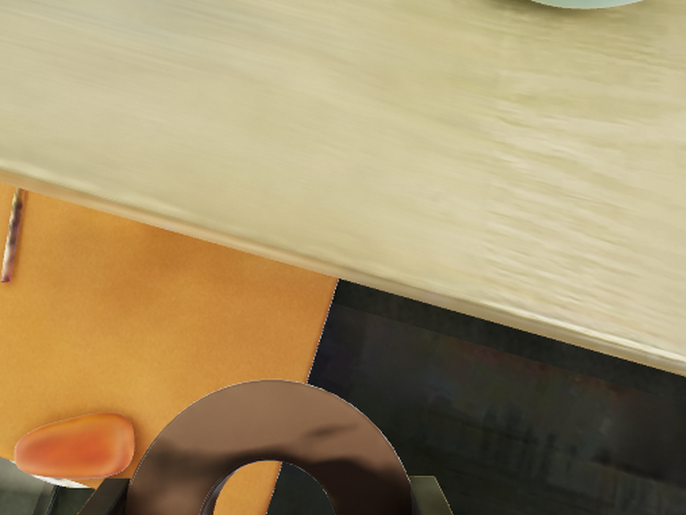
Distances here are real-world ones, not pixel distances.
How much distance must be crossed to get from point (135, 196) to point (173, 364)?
0.233 metres

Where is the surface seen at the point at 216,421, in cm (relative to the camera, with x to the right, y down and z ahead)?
(-3.3, 4.2, 13.1)

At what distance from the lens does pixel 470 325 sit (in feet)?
3.334

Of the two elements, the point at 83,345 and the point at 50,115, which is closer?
the point at 50,115

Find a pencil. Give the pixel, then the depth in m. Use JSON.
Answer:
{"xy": [7, 262], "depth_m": 0.429}

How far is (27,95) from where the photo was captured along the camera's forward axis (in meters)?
0.236

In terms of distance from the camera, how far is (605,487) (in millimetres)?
960

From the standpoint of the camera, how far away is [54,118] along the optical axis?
0.234 m

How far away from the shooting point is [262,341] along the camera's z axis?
433mm

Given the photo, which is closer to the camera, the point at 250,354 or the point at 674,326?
the point at 674,326

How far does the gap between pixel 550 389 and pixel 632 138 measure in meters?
0.843

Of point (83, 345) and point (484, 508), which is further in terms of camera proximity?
point (484, 508)

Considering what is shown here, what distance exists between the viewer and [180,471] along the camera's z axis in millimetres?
127

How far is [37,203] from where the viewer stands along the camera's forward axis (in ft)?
1.472

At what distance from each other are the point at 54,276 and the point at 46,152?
9.55 inches

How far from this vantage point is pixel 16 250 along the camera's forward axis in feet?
1.433

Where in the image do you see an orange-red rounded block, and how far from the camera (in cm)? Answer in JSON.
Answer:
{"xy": [81, 438], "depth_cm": 38.4}

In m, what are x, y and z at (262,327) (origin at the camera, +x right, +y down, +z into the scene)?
(-0.068, 0.060, 0.436)

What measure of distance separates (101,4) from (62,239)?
254 millimetres
